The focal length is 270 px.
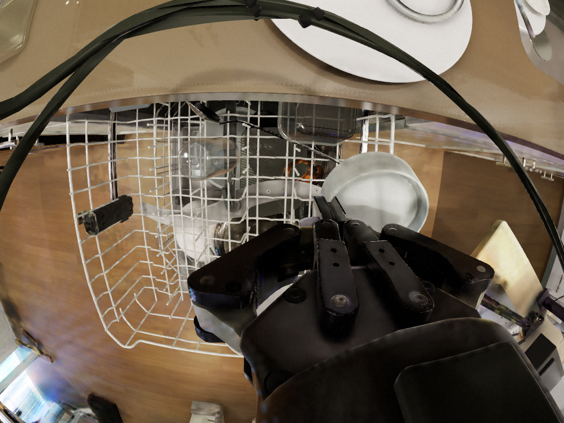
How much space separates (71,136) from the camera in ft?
2.27

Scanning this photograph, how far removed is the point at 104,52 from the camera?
6.3cm

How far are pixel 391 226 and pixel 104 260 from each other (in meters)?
1.52

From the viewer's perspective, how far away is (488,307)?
434 millimetres

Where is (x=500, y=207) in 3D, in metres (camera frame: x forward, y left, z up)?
(1.160, -1.243, 0.024)

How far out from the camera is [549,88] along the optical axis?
181mm

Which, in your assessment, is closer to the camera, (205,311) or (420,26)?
(205,311)

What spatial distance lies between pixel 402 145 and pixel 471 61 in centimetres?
98.6

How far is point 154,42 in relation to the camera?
0.590 feet

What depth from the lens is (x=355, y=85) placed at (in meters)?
0.19

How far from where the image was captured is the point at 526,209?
3.820 feet

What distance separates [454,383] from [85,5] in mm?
357

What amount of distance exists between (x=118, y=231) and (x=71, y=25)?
1.22 meters

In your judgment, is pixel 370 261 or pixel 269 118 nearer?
pixel 370 261

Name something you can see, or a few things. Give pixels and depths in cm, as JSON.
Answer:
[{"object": "ring", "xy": [411, 13], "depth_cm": 15.7}, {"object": "dark utensil", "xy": [204, 110], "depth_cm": 46.0}, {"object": "dishwasher rack", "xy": [97, 217], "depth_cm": 41.1}, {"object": "tumbler", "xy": [206, 156], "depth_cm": 36.6}]

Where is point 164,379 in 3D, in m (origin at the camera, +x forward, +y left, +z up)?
(1.437, 0.795, -1.143)

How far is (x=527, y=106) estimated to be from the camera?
7.45 inches

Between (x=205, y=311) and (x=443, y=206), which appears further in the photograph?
(x=443, y=206)
